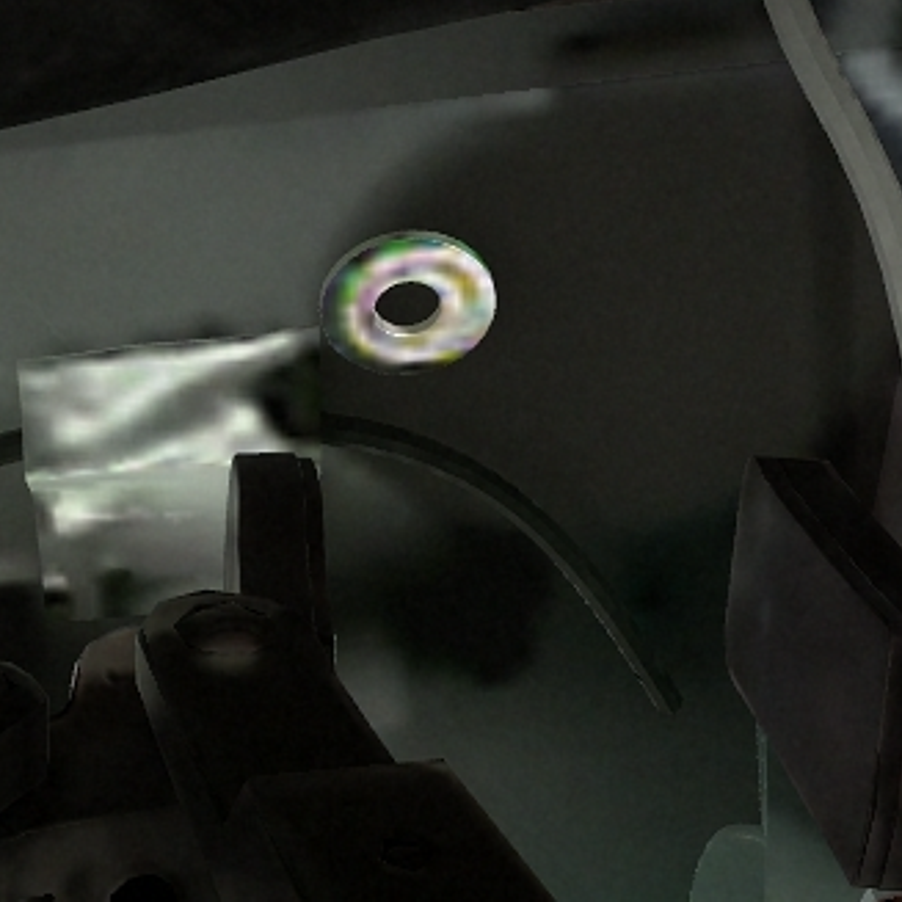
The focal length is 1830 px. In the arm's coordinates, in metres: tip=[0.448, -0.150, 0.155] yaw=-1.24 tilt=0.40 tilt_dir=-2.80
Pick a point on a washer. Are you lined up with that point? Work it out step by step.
Washer: pixel (412, 354)
Where the gripper would land: (432, 157)
Offset right in the image: about 0.000 m
Offset up in the image: about -0.028 m
Image right, in the arm's axes = (cos(yaw), sin(yaw)) = (cos(-1.24), sin(-1.24)) = (0.325, -0.946)
Image up, in the arm's axes = (-sin(yaw), cos(yaw)) = (0.946, 0.325)
Move = offset right * image right + offset up * image up = 0.000 * (0.325, -0.946) + (-0.028) * (0.946, 0.325) = (-0.026, -0.009) m
Goal = tip + move = (0.448, -0.150) + (-0.026, -0.009) = (0.422, -0.159) m
Length of the move = sqrt((-0.026)^2 + (-0.009)^2) = 0.028 m
Lined up (within 0.02 m)? 0.028 >= 0.02, so no
